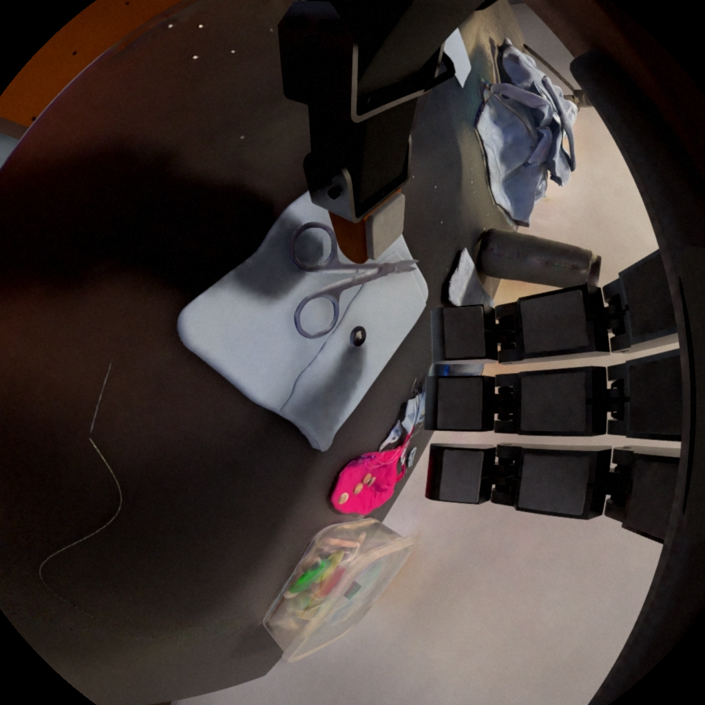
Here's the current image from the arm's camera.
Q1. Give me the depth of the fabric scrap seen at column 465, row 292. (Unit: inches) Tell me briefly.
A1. Approximately 10.6 inches.

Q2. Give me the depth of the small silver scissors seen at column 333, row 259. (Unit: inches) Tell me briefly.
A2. Approximately 5.7 inches.

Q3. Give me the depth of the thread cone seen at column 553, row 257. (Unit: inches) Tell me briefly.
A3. Approximately 8.8 inches.

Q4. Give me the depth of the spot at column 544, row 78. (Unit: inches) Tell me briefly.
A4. Approximately 6.8 inches.

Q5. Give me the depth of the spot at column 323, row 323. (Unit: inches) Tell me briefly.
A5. Approximately 6.3 inches.

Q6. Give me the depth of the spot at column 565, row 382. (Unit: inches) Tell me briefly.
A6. Approximately 4.3 inches.

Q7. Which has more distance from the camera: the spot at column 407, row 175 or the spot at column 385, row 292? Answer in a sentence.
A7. My answer is the spot at column 385, row 292.

